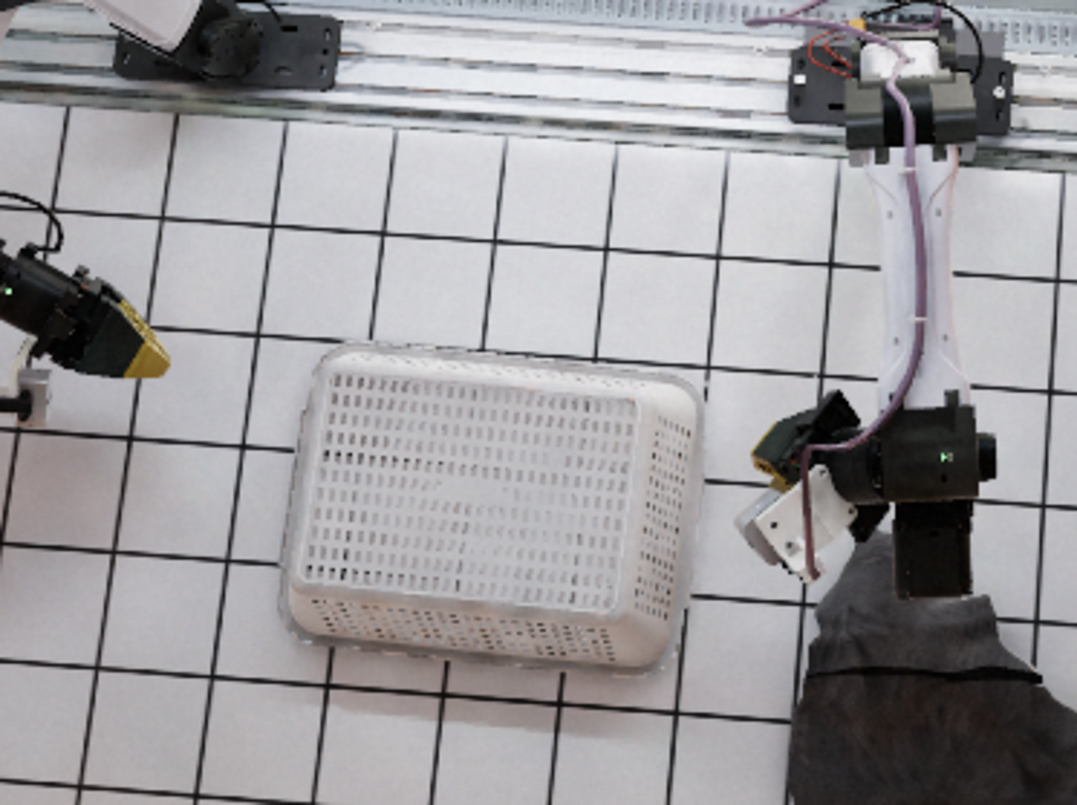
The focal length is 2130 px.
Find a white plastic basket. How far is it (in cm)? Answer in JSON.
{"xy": [622, 647], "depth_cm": 176.7}
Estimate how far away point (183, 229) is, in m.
1.90
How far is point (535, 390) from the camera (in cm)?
175.4
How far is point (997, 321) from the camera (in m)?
1.86
